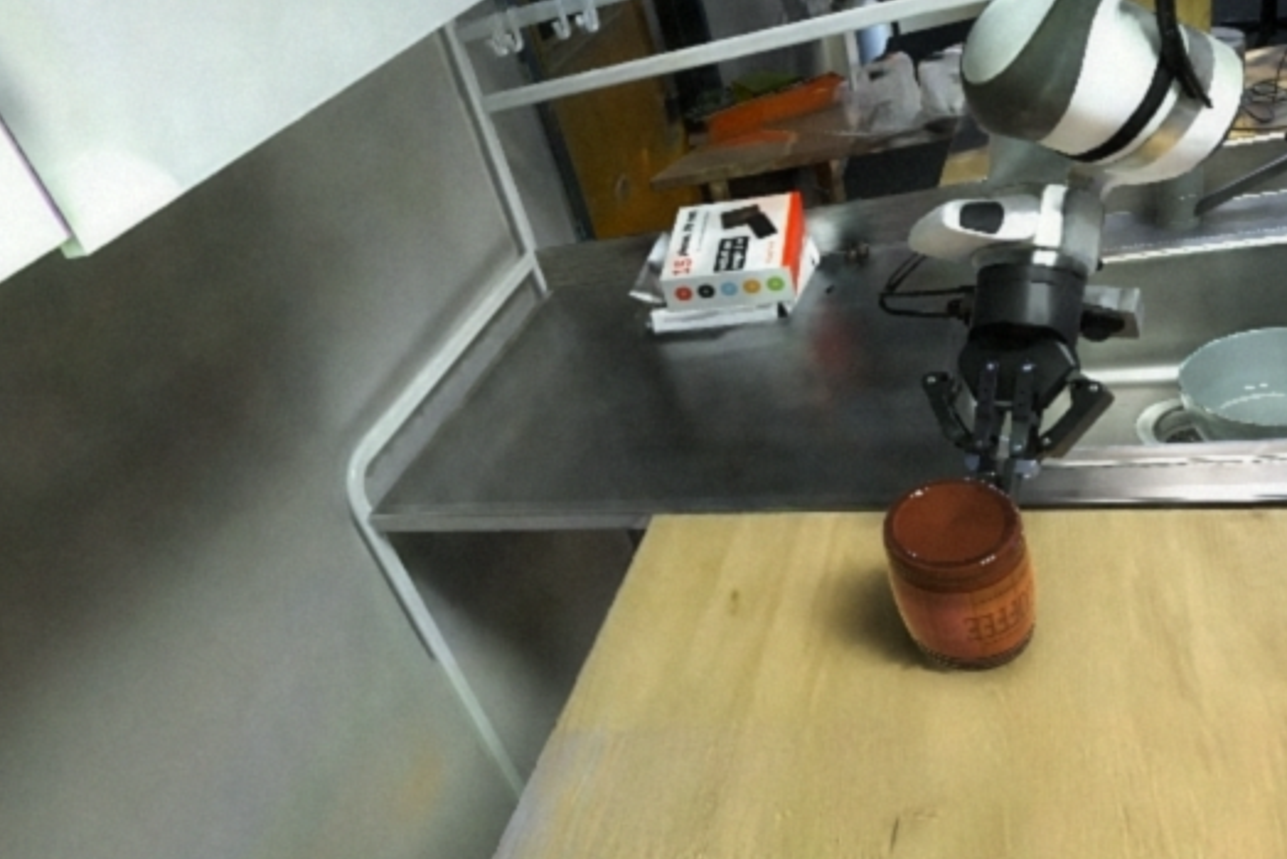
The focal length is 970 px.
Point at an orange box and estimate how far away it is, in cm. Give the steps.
Position in the image: (788, 107)
Edges: (689, 133), (848, 85)
Size in the image = √((848 − 689)² + (133 − 85)²) = 166 px
Actual size ≈ 33.5 cm
Depth = focal length × actual size / size in the image = 970 × 33.5 / 166 = 195.8 cm
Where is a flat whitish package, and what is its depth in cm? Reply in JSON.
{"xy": [645, 318], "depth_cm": 125.6}
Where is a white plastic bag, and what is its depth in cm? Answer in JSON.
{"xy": [887, 102], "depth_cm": 175.0}
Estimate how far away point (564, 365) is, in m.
1.266
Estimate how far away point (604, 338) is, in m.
1.298
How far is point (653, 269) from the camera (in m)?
1.306
